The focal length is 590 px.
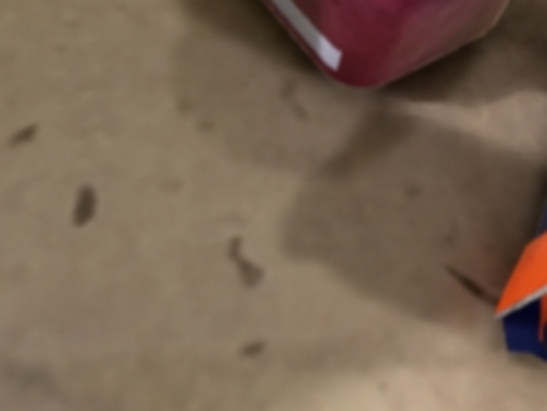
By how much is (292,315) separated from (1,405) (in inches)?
2.88

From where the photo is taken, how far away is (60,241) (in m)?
0.17

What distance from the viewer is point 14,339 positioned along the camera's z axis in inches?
6.28

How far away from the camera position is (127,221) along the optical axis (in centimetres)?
17.6

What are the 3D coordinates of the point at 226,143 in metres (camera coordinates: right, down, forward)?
(-0.014, -0.020, 0.190)

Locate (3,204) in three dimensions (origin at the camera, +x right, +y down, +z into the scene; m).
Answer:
(-0.075, -0.001, 0.175)

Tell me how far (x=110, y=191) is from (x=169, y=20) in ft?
0.23

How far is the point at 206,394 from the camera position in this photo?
0.16m

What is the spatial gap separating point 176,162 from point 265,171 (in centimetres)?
2.8

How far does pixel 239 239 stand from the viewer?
6.94 inches

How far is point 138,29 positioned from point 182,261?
0.09 metres

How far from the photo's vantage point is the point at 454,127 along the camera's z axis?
201 millimetres

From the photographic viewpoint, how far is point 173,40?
8.14 inches

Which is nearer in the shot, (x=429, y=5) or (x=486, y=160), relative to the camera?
(x=429, y=5)

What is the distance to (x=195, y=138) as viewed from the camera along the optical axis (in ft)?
0.62

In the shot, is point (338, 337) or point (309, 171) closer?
point (338, 337)

